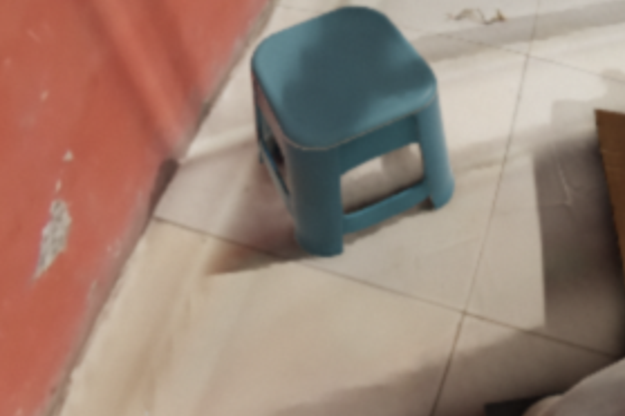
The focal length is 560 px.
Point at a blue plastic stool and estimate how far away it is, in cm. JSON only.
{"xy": [348, 104], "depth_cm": 77.5}
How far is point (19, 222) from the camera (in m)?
0.719
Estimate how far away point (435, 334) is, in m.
0.887
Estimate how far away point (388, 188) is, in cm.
101.6
